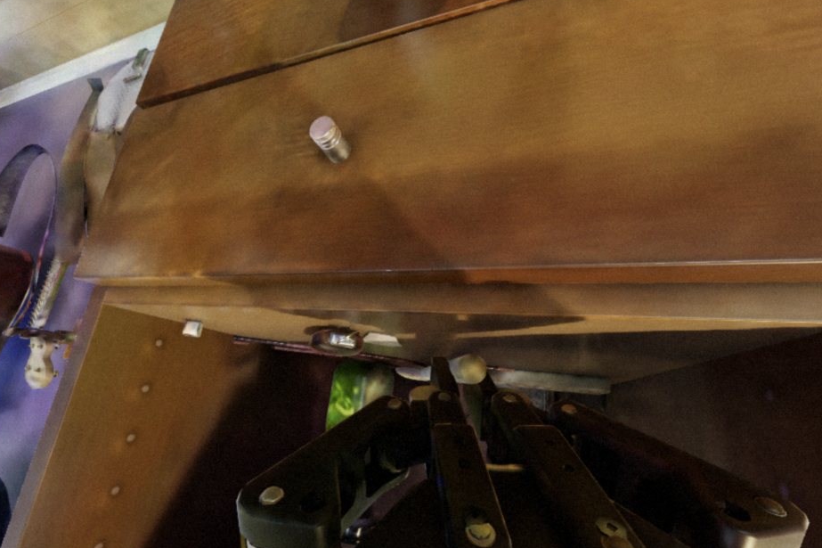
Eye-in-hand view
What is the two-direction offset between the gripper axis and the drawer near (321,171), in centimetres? 6cm left; 10cm up
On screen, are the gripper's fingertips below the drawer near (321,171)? yes
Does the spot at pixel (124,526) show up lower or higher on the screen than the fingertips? lower
